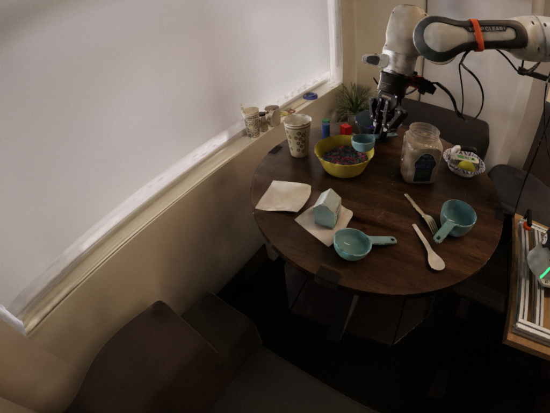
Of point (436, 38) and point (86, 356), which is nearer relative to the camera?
point (436, 38)

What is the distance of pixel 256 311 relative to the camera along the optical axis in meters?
1.620

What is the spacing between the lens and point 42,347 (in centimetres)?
68.9

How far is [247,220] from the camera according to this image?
157.9 centimetres

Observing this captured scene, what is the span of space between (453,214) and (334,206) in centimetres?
31.8

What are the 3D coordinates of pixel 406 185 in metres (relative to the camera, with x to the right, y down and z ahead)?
(0.372, -0.059, 0.721)

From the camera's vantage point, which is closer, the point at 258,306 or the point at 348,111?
the point at 258,306

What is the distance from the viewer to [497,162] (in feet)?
5.876

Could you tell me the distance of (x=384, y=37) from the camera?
1811 mm

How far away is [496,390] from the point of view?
957 millimetres

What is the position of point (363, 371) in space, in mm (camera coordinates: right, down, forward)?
(480, 889, 1256)

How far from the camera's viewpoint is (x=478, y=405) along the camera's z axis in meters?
0.935

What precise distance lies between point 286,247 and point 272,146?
1012mm

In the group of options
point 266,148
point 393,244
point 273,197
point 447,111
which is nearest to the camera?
point 393,244

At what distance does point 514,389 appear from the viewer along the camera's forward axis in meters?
0.912

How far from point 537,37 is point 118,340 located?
4.738 ft

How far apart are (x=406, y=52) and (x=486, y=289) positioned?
1.745 metres
